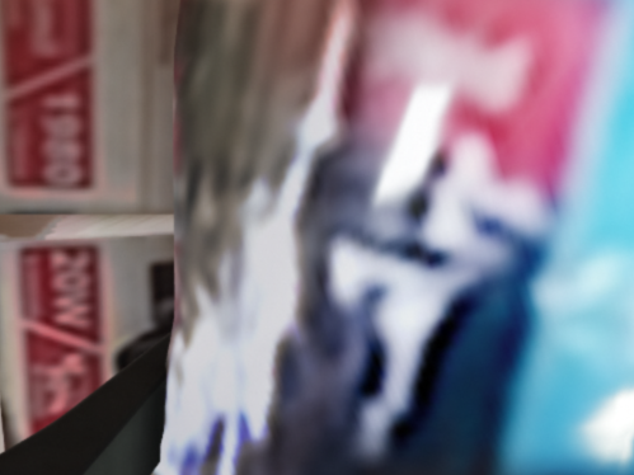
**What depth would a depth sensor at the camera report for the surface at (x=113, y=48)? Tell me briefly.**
Depth: 11.8 centimetres.

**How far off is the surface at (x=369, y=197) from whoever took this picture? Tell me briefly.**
That's 6.0 centimetres.

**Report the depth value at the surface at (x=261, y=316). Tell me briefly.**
The surface at (x=261, y=316) sits about 7.4 centimetres away.

